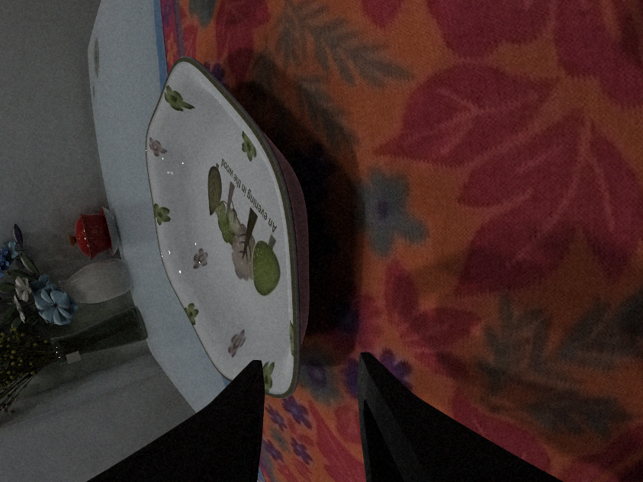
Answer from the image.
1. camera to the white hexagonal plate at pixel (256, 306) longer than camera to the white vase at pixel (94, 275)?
no
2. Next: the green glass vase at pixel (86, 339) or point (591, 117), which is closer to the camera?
point (591, 117)
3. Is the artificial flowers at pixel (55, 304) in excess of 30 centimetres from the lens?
yes
